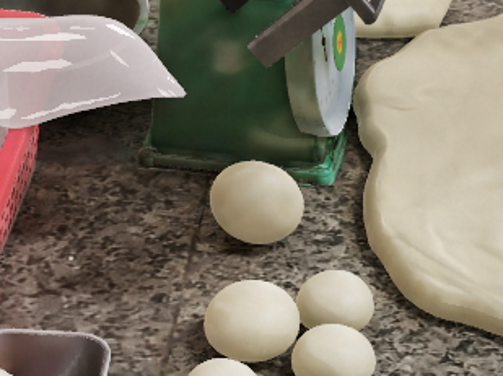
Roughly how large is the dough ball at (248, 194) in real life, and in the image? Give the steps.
Actual size ≈ 6.3 cm
Edge pixels: (224, 170), (287, 234)
Size in pixels = √((287 − 224)² + (234 − 170)²) = 90 px
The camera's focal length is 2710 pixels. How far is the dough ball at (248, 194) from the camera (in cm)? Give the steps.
Depth = focal length × actual size ÷ size in pixels = 2710 × 6.3 ÷ 90 = 189.7 cm
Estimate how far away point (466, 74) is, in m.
2.032
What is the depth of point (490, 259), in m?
1.854
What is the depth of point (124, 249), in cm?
191.5
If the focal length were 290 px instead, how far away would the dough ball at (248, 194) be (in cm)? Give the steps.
Depth = focal length × actual size ÷ size in pixels = 290 × 6.3 ÷ 90 = 20.3 cm
